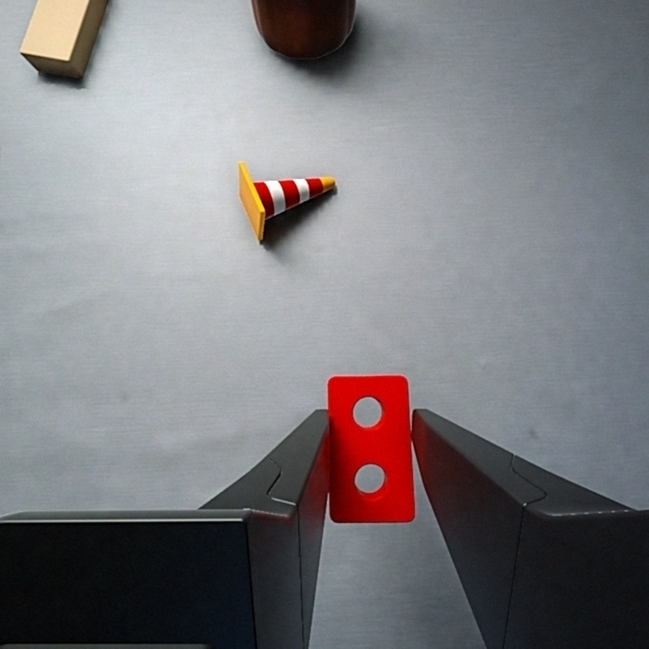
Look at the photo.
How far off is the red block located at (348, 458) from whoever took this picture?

About 10.3 centimetres from the camera.

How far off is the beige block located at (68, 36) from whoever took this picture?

About 18.3 centimetres from the camera.

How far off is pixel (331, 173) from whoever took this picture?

About 18.4 centimetres from the camera.

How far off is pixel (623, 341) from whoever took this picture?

About 17.1 centimetres from the camera.

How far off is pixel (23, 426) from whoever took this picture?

About 16.7 centimetres from the camera.

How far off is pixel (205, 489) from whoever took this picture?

About 16.2 centimetres from the camera.

